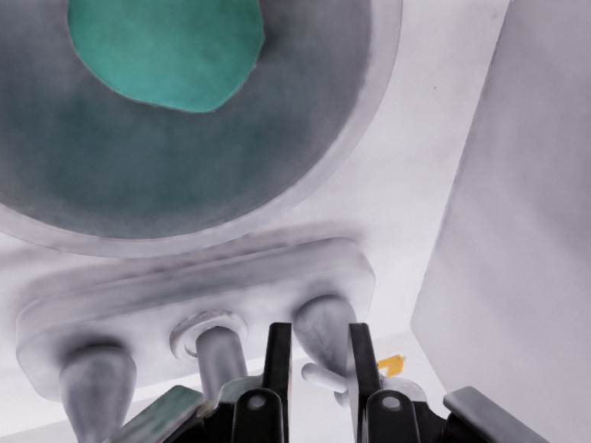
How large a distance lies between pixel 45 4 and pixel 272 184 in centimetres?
10.8

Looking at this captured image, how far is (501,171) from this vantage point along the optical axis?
0.204 m

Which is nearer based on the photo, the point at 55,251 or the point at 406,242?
the point at 55,251

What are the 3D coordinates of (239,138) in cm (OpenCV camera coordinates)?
(-2.5, -3.7, 22.6)

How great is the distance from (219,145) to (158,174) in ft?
0.097

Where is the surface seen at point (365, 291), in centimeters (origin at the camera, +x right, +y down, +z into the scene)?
(3.4, 3.3, 24.1)

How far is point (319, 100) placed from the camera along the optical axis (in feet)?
0.677

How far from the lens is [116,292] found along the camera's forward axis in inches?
8.25

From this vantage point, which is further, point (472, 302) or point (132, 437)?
point (472, 302)

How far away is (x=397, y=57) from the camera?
0.182 metres

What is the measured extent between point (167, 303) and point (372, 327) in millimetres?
140

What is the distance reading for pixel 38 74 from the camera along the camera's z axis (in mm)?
197

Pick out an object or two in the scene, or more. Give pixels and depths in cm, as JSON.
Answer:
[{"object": "tap handle", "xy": [90, 411], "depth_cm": 19.2}]

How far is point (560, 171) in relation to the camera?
0.568ft

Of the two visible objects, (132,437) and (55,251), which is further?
(55,251)

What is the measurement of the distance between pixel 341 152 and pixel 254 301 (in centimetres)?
7.5

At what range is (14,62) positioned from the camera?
0.189 metres

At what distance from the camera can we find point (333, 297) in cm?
23.1
